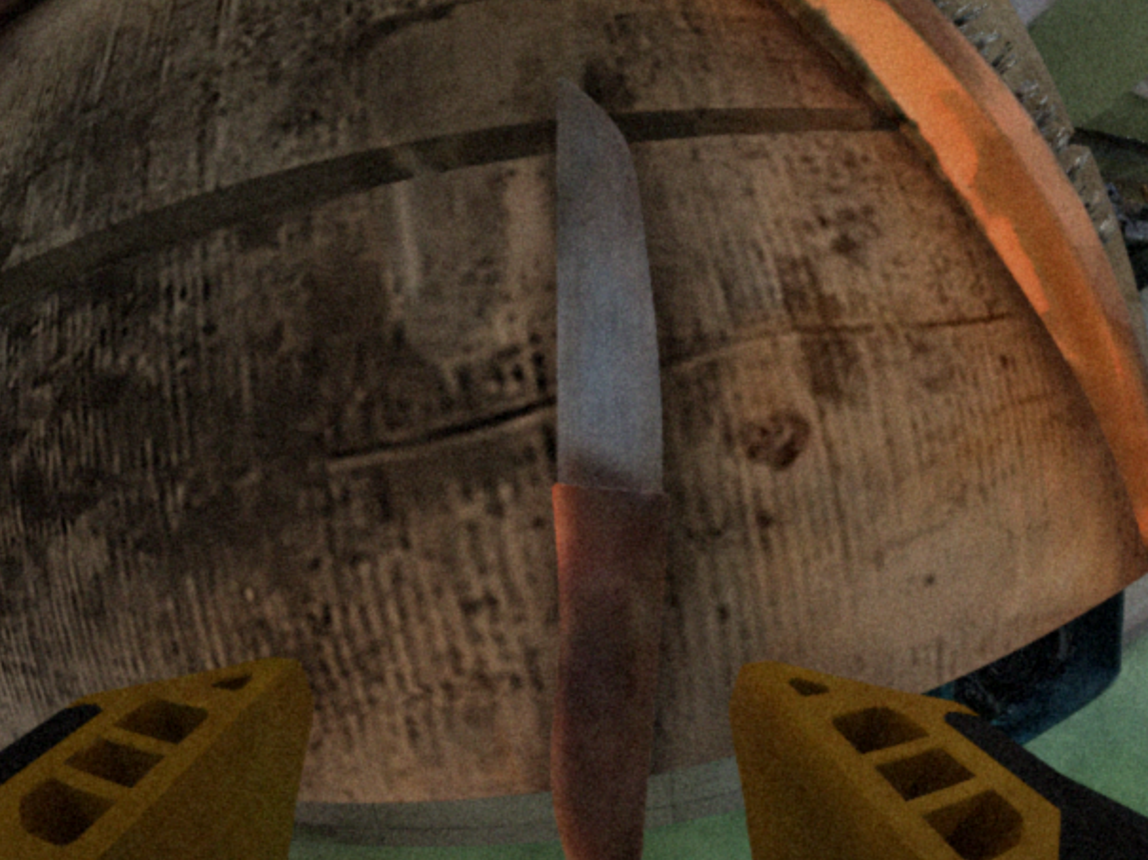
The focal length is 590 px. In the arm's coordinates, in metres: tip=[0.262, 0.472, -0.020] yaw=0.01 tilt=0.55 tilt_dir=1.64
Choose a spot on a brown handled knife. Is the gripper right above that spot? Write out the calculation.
Brown handled knife: pixel (615, 665)
Where the gripper would land: (522, 656)
Error right in the image ≈ 0.018 m
Error up in the image ≈ 0.002 m
Image right, in the arm's axes = (cos(yaw), sin(yaw)) = (cos(0.01), sin(0.01)) = (1.000, 0.010)
Image up, in the arm's axes = (-sin(yaw), cos(yaw)) = (-0.010, 1.000)
Move = error right × image right + error up × image up = 0.018 × (1.000, 0.010) + 0.002 × (-0.010, 1.000) = (0.018, 0.002) m
New position = tip + move = (0.262, 0.472) + (0.018, 0.002) = (0.280, 0.474) m
Length of the move = √(0.018² + 0.002²) = 0.018 m
Lined up (within 0.02 m)? 0.018 < 0.02, so yes
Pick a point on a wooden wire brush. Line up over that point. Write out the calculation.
Wooden wire brush: pixel (991, 168)
Where the gripper would land: (522, 656)
Error right in the image ≈ 0.108 m
Error up in the image ≈ 0.102 m
Image right, in the arm's axes = (cos(yaw), sin(yaw)) = (cos(0.01), sin(0.01)) = (1.000, 0.010)
Image up, in the arm's axes = (-sin(yaw), cos(yaw)) = (-0.010, 1.000)
Move = error right × image right + error up × image up = 0.108 × (1.000, 0.010) + 0.102 × (-0.010, 1.000) = (0.107, 0.103) m
New position = tip + move = (0.262, 0.472) + (0.107, 0.103) = (0.369, 0.575) m
Length of the move = √(0.107² + 0.103²) = 0.149 m
Lined up already (within 0.02 m)? 0.149 ≥ 0.02, so no
